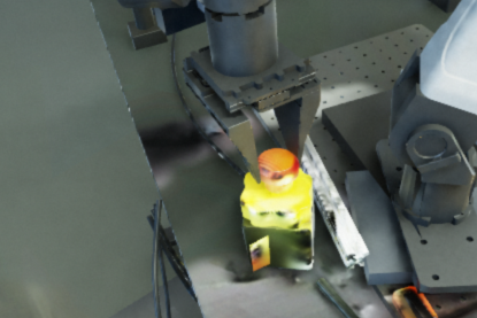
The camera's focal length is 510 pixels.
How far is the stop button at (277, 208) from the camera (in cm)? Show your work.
Physical size ≈ 6.8 cm
Endpoints: (241, 209), (313, 208)
Size in pixels = √((313 − 241)² + (209 − 208)²) = 72 px
Depth = focal length × physical size ÷ size in pixels = 510 × 6.8 ÷ 72 = 48.2 cm
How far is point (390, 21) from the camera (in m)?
0.826
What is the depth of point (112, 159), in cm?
226.0
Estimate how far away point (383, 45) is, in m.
0.765
